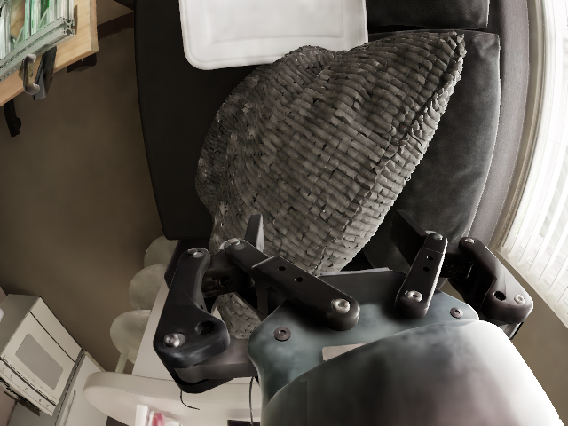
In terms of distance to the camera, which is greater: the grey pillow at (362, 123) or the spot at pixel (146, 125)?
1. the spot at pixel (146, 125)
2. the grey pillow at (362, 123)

1

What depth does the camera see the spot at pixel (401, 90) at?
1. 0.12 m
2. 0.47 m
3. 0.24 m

3

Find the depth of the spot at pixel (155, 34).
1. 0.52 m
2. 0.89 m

1

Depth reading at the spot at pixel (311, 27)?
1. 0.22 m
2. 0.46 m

2

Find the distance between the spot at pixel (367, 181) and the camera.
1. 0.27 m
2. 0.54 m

1

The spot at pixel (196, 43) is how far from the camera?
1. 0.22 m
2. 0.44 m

2

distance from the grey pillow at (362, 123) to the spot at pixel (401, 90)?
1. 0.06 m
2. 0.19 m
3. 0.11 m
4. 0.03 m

1

